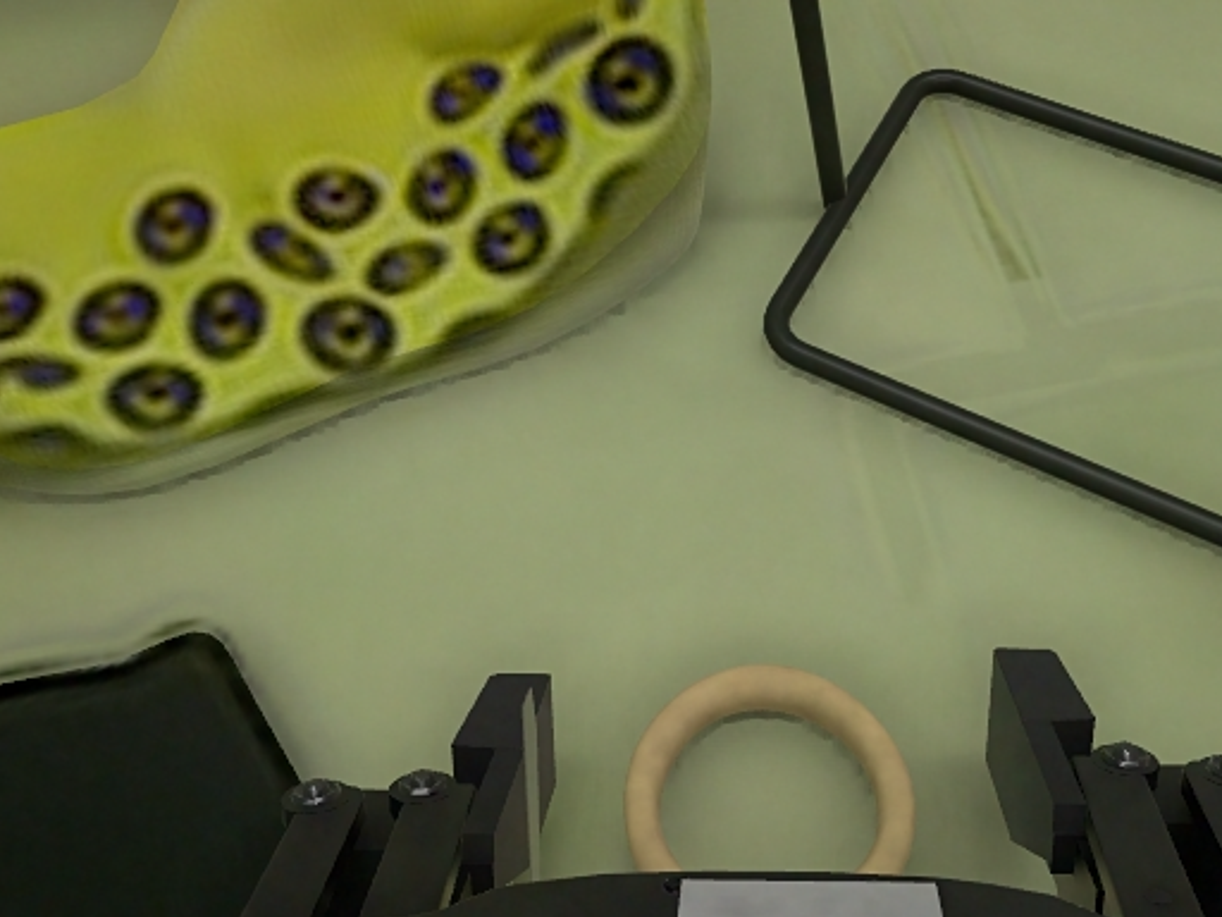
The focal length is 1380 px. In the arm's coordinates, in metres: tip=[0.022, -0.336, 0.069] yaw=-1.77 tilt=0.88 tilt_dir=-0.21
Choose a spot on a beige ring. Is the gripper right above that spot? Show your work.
Beige ring: pixel (826, 705)
Where the gripper would land: (769, 788)
Error right in the picture ≈ 0.007 m
Error up in the picture ≈ 0.010 m
Picture right, in the arm's axes = (cos(yaw), sin(yaw)) = (cos(-1.77), sin(-1.77)) = (-0.198, -0.980)
Picture up, in the arm's axes = (-sin(yaw), cos(yaw)) = (0.980, -0.198)
Move = error right * picture right + error up * picture up = 0.007 * (-0.198, -0.980) + 0.010 * (0.980, -0.198) = (0.008, -0.009) m
Goal = tip + move = (0.022, -0.336) + (0.008, -0.009) = (0.030, -0.345) m
Length of the move = sqrt(0.008^2 + (-0.009)^2) = 0.012 m
Lined up (within 0.02 m)? 0.012 < 0.02, so yes
